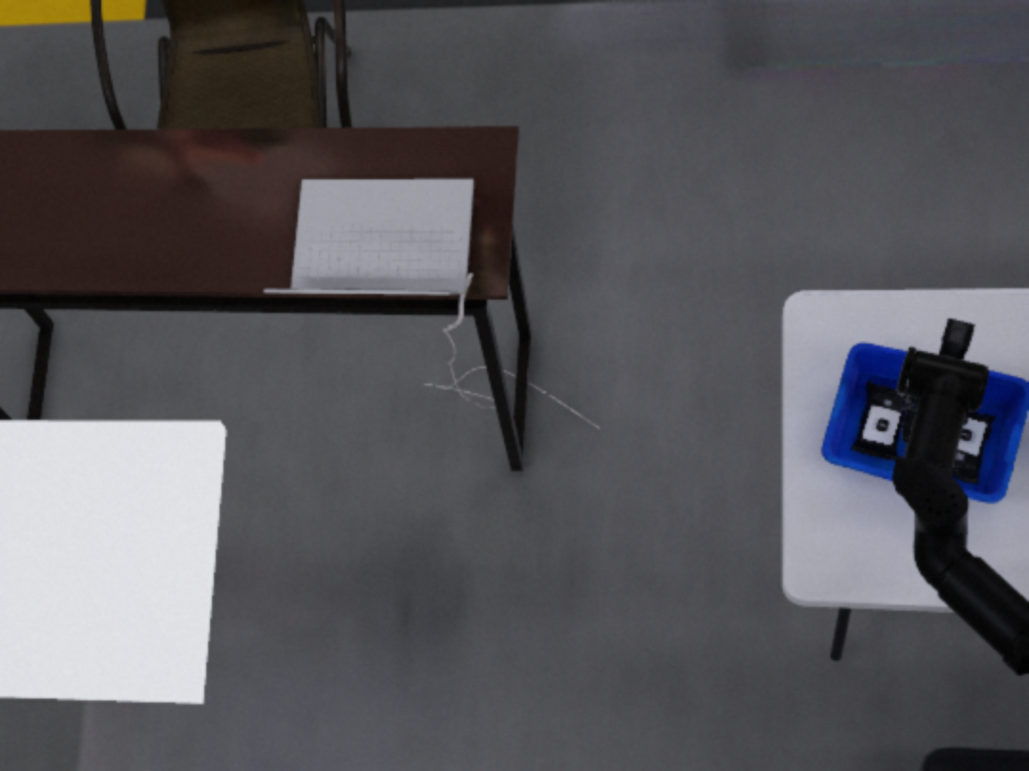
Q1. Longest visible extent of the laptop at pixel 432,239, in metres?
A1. 0.32

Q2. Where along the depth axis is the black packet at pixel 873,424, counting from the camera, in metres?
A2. 3.40

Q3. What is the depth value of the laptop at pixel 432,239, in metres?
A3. 3.45

